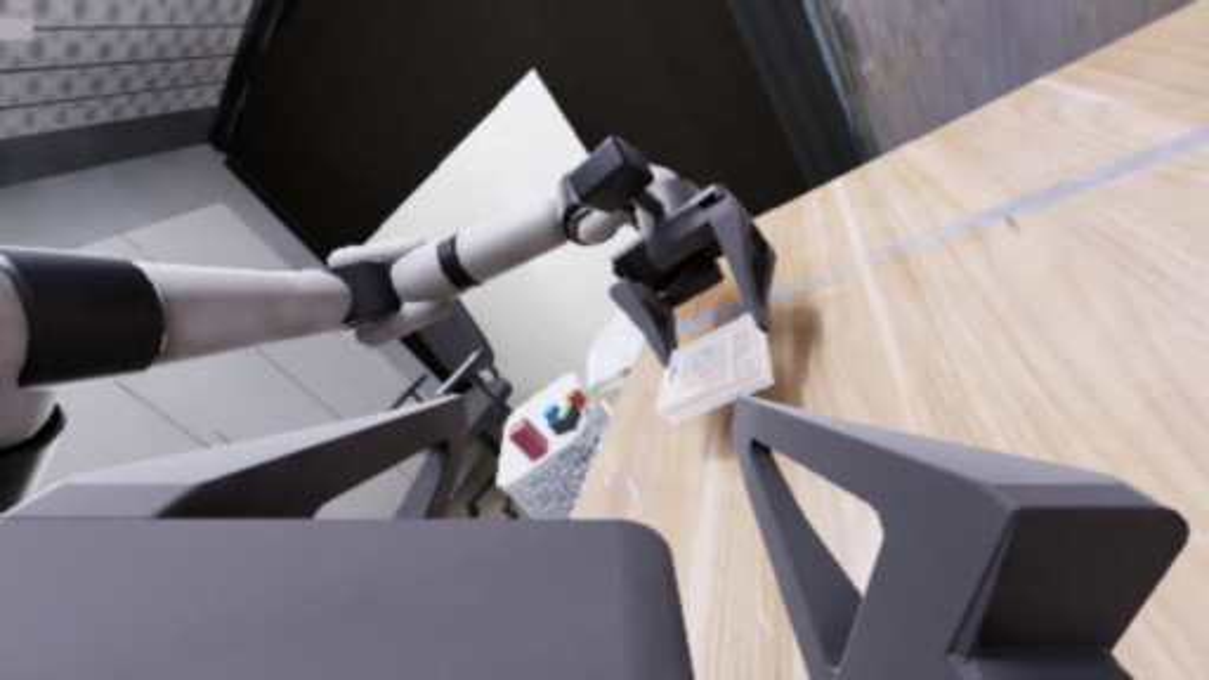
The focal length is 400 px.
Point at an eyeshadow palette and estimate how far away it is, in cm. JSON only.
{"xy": [707, 376], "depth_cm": 23.7}
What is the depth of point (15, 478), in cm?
25.7
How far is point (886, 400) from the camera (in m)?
0.213
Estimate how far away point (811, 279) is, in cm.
34.4
